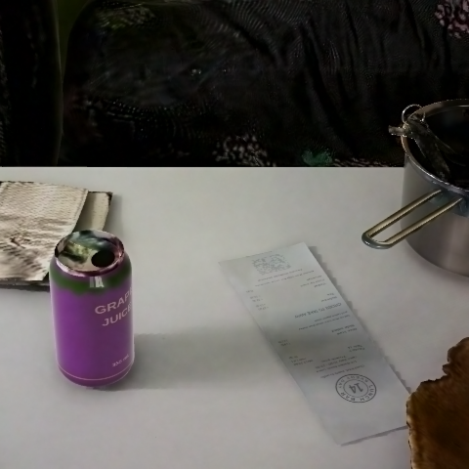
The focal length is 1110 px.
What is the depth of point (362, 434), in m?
0.88
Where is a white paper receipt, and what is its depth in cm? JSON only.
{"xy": [375, 405], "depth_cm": 90.3}
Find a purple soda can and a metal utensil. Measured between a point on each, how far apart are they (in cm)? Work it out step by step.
Purple soda can: at (92, 269), depth ≈ 86.3 cm
Metal utensil: at (420, 133), depth ≈ 104.3 cm
Gap in the image plane ≈ 32.1 cm
Depth gap = 104.3 − 86.3 = 18.0 cm
Total distance = √(gap in the image plane² + depth gap²) = √(32.1² + 18.0²) = 36.8 cm
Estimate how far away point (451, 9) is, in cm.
153.8
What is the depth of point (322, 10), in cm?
154.4
